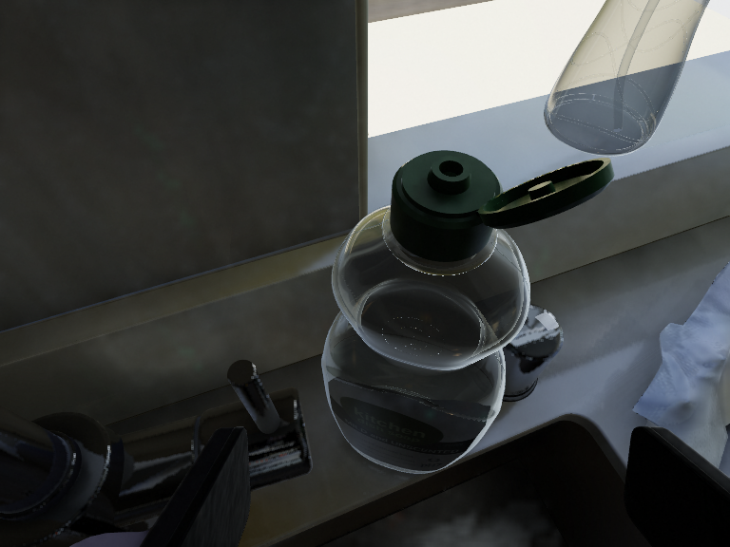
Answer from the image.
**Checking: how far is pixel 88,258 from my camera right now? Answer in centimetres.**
20.3 cm

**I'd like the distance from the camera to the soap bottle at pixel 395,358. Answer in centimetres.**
14.8 cm

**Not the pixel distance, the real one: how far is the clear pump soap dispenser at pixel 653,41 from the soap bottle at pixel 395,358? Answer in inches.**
9.3 in

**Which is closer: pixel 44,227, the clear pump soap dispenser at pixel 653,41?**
Pixel 44,227

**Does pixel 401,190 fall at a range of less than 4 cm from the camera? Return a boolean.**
False

